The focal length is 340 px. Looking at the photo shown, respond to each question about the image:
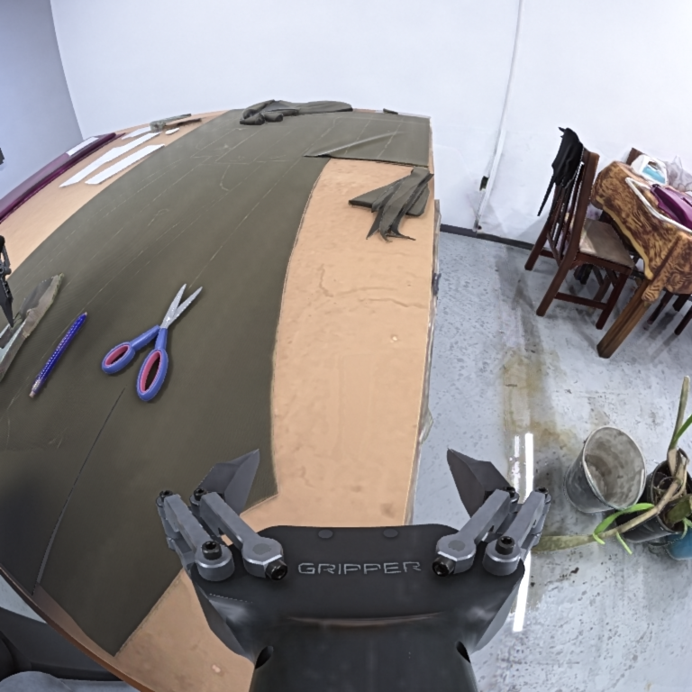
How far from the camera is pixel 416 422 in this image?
1.042ft

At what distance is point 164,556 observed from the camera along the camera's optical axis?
229 mm

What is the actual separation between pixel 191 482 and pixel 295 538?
23.2cm

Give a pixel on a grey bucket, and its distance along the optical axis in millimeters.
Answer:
(605, 457), 1057 millimeters

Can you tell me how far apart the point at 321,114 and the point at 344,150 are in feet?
1.579

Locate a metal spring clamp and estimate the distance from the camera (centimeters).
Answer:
[29, 321], 39.1 centimeters

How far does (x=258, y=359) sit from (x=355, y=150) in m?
0.665

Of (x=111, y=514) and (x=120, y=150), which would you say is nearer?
(x=111, y=514)

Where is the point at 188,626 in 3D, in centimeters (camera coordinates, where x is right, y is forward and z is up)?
(-12.8, 19.3, -22.9)

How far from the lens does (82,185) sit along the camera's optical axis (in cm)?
82.5

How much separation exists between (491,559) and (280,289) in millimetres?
404

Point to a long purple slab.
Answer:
(24, 192)

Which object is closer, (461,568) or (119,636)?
(461,568)

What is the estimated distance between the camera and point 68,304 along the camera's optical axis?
436mm

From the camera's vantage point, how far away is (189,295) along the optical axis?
1.423ft

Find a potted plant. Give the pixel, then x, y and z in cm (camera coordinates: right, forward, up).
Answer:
(666,515), at (116.8, 75.0, -61.9)

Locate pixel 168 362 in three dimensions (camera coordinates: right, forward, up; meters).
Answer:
(-0.205, 0.361, -0.019)

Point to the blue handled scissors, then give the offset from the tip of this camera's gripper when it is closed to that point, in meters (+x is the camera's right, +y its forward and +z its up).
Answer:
[110,357], offset (-0.293, 0.163, 0.043)

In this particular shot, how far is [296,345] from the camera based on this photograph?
378mm

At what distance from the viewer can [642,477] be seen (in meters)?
0.831

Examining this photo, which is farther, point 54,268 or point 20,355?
point 54,268

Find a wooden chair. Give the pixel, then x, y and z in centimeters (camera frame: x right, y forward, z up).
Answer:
[579, 229], at (102.7, 120.7, 51.2)

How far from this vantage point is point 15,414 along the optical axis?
0.305m
